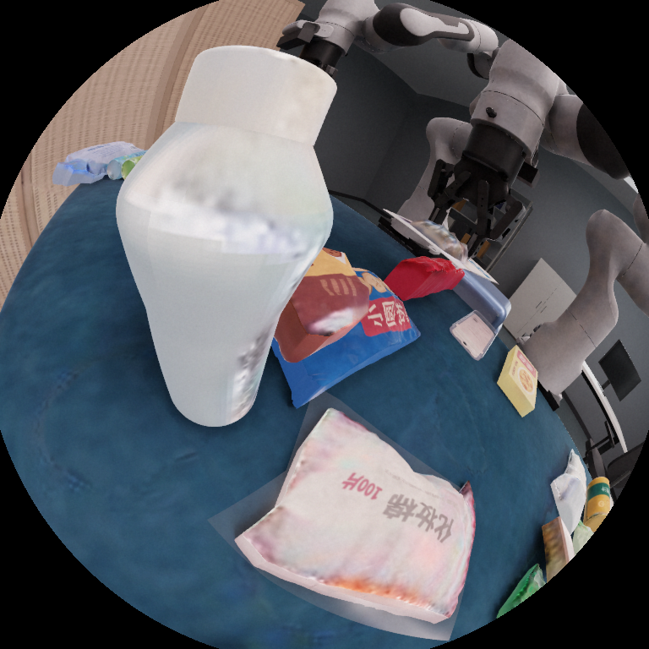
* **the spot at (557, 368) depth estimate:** 29.4 centimetres
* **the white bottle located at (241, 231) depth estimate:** 4.0 centimetres
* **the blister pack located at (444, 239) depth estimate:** 22.8 centimetres
